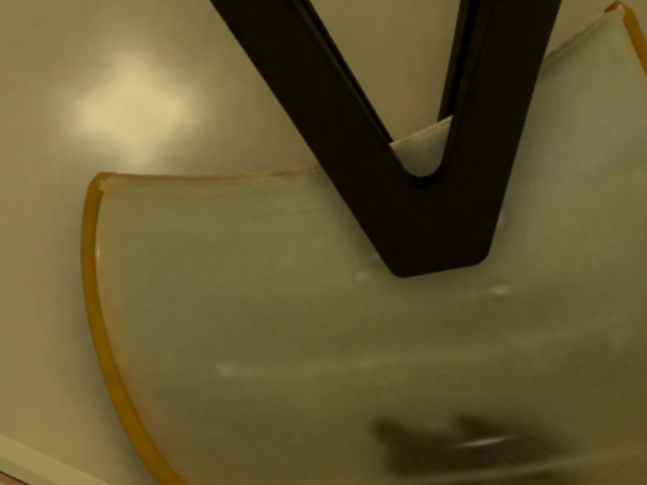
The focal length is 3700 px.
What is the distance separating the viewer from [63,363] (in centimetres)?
57.6

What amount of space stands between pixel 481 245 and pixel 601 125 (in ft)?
0.084

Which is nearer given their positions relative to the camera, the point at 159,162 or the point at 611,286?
the point at 611,286

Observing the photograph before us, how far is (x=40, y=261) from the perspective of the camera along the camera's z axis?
590 millimetres

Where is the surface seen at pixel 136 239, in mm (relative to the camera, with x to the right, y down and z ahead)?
(-28, 0, 556)

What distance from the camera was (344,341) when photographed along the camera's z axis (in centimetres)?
55.9

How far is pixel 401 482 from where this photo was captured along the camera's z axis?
545 mm

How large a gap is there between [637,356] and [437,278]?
0.032 meters

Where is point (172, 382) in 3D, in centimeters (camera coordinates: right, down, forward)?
(-2.3, 2.1, 55.6)

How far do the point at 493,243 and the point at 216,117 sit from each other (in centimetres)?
6.8

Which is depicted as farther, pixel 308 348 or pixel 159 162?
pixel 159 162

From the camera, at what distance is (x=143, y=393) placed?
55.4cm

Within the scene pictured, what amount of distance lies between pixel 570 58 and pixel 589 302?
0.122 feet

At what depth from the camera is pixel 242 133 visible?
604mm

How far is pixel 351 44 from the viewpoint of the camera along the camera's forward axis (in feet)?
2.015

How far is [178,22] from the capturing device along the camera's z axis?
2.037 ft

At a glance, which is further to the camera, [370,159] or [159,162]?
[159,162]

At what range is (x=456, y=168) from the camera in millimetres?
546

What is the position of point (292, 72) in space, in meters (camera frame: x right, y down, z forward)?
(-0.005, -0.025, 0.533)

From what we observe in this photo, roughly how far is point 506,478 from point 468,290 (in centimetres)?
3.2

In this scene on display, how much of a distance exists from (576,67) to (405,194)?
0.032 meters
